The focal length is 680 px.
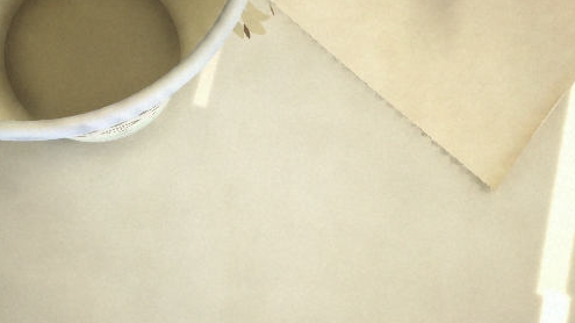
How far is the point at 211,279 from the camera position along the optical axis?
0.761 ft

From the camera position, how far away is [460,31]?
10.08 inches

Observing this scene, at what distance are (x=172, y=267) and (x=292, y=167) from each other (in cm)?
5.4

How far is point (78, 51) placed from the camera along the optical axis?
225mm

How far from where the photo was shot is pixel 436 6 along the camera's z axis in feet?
0.838

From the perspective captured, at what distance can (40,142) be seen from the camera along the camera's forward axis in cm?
22.7

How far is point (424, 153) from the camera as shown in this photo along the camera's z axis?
25.0cm

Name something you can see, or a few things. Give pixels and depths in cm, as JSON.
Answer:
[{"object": "paper towel sheet", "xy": [421, 11], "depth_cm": 25.4}]

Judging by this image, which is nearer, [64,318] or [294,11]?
[64,318]

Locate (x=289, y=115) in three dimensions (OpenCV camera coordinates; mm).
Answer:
(1, -16, 243)

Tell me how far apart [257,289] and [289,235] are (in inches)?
0.86

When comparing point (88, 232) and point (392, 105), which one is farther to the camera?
point (392, 105)

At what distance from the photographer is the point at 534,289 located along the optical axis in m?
0.251

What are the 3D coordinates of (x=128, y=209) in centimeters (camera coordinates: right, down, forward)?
(-5.4, 1.7, 23.0)

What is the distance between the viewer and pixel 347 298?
23.9 cm

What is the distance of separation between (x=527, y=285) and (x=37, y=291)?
0.172m

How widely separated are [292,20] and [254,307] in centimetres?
10.3
